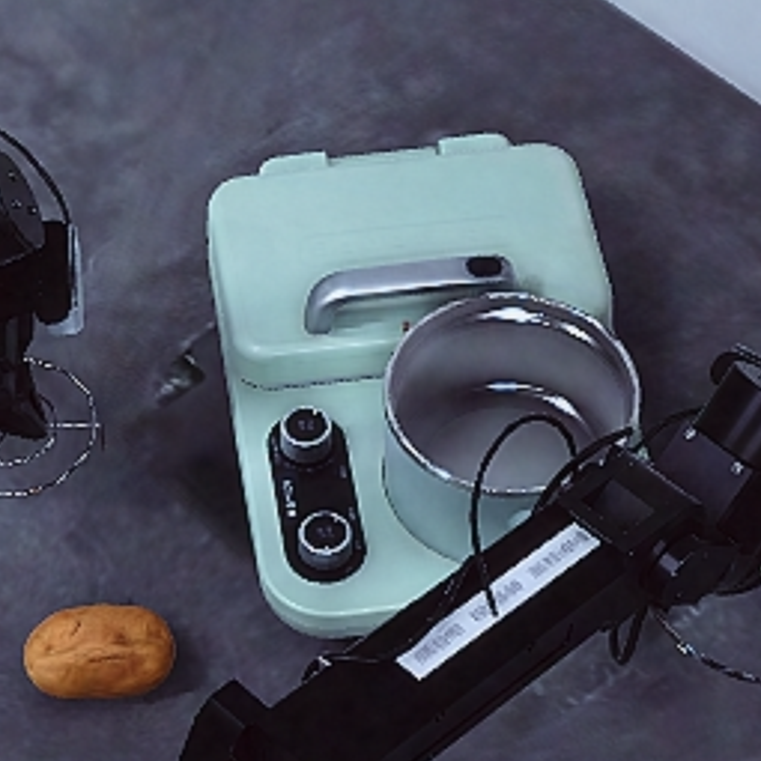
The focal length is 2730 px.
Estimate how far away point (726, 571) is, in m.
1.334
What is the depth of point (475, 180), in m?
1.867
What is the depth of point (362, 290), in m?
1.767
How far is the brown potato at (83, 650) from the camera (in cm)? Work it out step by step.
Actual size ≈ 9.6 cm
Edges: (24, 650), (175, 650)
Size in the image = 175 - 24 = 151 px
Depth = focal length × actual size / size in the image = 2730 × 9.6 / 151 = 173.6 cm
